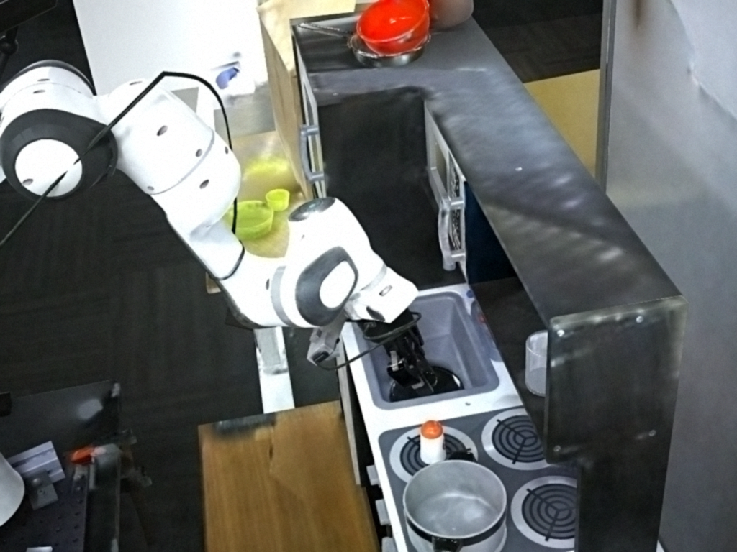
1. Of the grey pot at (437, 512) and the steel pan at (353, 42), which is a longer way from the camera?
the steel pan
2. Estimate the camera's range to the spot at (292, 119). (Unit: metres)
2.19 metres
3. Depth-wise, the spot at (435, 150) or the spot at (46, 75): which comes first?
the spot at (46, 75)
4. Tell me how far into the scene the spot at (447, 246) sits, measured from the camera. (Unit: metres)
1.30 metres
